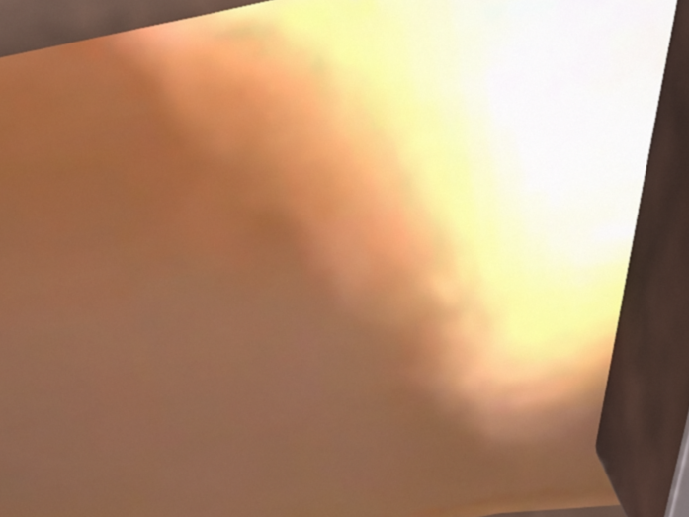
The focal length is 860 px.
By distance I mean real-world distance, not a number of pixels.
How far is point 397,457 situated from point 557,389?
0.113 ft

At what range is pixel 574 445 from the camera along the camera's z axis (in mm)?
174

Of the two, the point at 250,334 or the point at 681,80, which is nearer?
the point at 681,80

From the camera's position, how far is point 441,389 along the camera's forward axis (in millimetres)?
169

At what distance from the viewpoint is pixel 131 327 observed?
16.4 cm

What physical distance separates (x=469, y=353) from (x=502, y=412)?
15 mm

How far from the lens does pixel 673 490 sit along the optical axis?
0.135 meters

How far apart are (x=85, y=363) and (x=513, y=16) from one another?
0.102 m

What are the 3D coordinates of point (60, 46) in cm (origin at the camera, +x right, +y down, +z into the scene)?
(-4.8, -3.5, 14.4)

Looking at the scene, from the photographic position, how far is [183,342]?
0.543 feet

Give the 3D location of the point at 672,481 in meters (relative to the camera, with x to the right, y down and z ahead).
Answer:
(0.051, 0.035, 0.136)

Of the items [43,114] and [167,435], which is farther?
[167,435]

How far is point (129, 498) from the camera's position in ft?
0.588

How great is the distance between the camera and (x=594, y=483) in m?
0.177

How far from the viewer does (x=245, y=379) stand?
0.168m

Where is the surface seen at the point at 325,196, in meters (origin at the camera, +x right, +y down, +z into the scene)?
(-0.003, -0.011, 0.154)

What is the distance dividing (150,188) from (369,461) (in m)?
0.070

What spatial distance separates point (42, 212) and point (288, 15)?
0.186 ft

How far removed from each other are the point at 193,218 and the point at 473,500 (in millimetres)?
82

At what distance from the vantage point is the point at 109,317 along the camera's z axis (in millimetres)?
163
